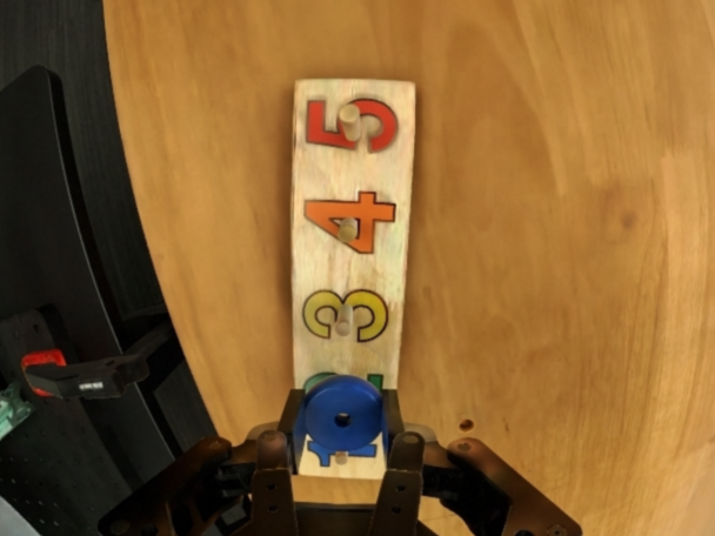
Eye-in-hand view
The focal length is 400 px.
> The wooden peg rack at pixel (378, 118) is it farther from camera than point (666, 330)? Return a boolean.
false
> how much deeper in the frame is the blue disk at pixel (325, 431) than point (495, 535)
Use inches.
2.6
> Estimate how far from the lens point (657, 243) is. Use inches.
7.4
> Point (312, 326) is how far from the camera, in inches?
7.5
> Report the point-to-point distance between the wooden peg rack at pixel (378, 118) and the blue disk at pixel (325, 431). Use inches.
5.6
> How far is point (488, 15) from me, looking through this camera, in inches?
6.6
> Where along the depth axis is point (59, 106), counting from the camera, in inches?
7.3
